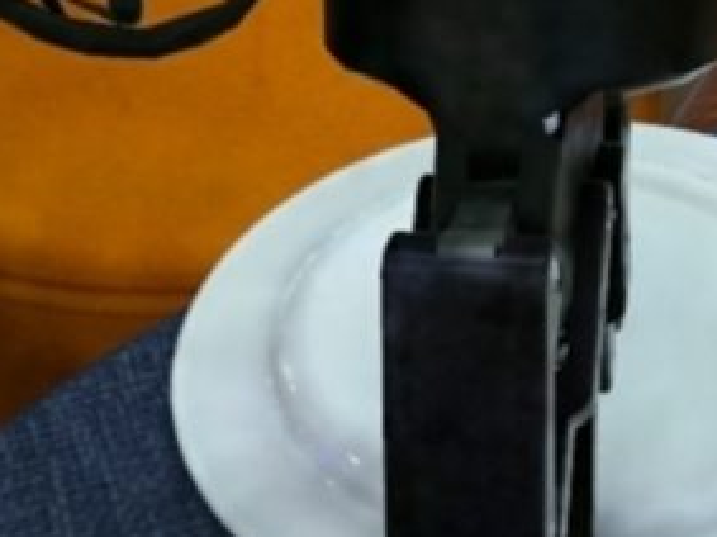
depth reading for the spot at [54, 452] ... 55.8 centimetres
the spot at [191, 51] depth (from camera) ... 117.1 centimetres
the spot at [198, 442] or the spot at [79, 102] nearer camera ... The spot at [198, 442]
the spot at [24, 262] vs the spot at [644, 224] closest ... The spot at [644, 224]
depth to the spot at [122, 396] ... 57.2 centimetres
